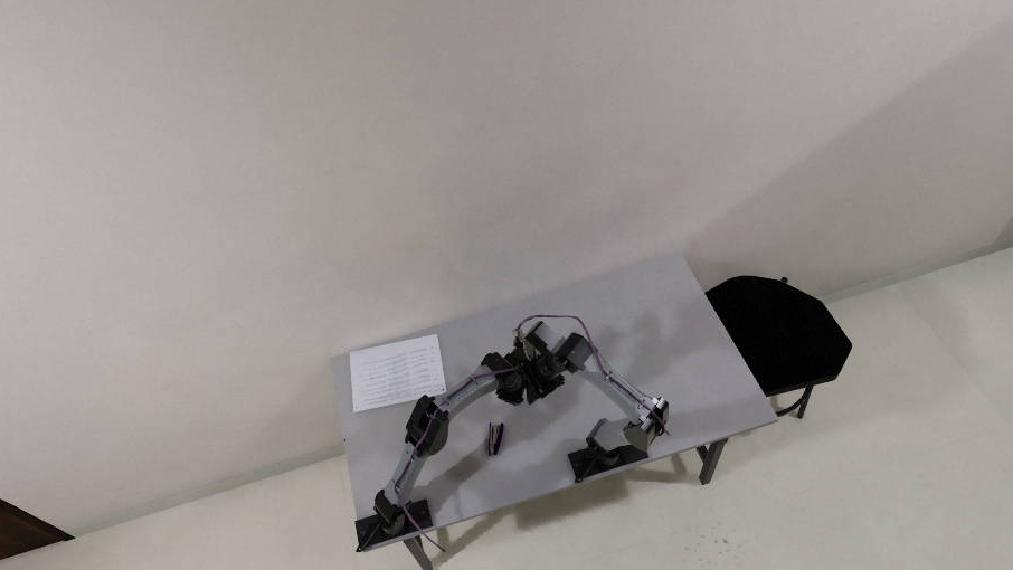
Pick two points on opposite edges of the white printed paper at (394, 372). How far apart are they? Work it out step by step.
Physical size ≈ 29.2 cm
Edge pixels: (351, 382), (441, 363)
Apparent size = sqrt((441 - 351)^2 + (382 - 363)^2) = 92 px
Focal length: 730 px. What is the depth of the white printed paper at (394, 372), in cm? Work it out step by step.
Distance = focal length * physical size / apparent size = 730 * 29.2 / 92 = 231.7 cm
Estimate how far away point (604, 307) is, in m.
2.327
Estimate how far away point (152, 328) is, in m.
2.029
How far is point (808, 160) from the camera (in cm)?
221.4
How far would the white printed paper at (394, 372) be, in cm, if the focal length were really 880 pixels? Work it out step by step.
Distance = focal length * physical size / apparent size = 880 * 29.2 / 92 = 279.3 cm
